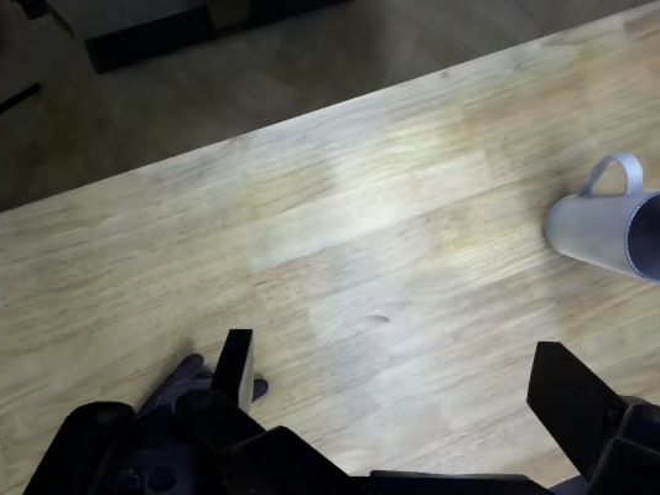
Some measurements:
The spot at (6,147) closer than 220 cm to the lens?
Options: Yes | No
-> Yes
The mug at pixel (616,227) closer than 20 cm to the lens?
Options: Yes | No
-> No
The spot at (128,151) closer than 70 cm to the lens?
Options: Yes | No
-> No
